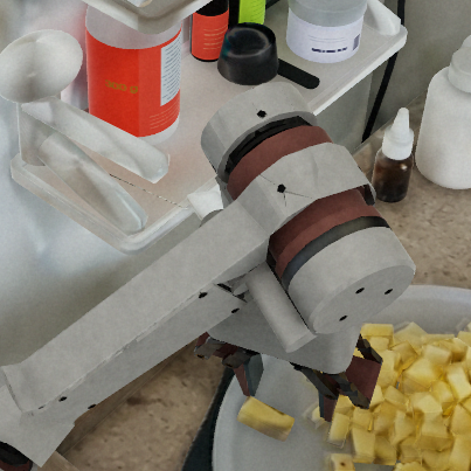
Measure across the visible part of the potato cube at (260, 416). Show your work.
True span ≈ 3.6 cm
Opposite edges: (241, 407), (289, 431)
Span in the image = √((289 − 241)² + (431 − 407)²) = 54 px
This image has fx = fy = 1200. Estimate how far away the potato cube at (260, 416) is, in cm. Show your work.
Depth = focal length × true span ÷ span in the image = 1200 × 3.6 ÷ 54 = 80.0 cm
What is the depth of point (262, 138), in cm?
46.6
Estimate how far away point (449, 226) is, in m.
0.983
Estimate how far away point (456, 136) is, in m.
0.972
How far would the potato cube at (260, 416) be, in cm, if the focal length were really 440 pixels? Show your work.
Depth = focal length × true span ÷ span in the image = 440 × 3.6 ÷ 54 = 29.3 cm
